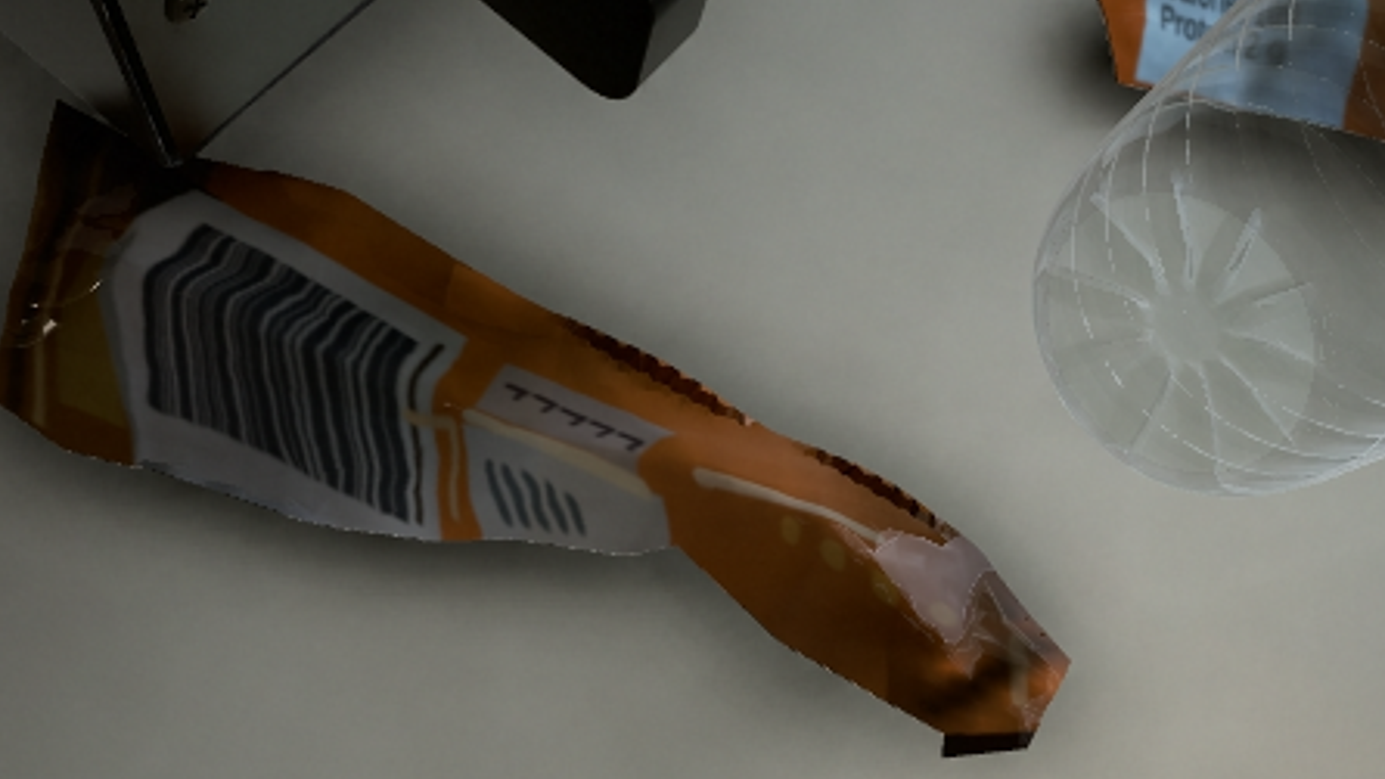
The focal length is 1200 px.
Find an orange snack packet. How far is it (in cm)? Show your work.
Location: (346, 383)
Opposite edges: (22, 256), (1024, 605)
Size in the image = √((1024 − 22)² + (605 − 256)²) = 1061 px
Physical size ≈ 13.6 cm
Distance from the camera = focal length × physical size ÷ size in the image = 1200 × 13.6 ÷ 1061 = 15.4 cm
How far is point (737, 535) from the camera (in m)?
0.156
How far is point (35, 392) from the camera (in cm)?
14.9
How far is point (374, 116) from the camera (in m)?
0.180
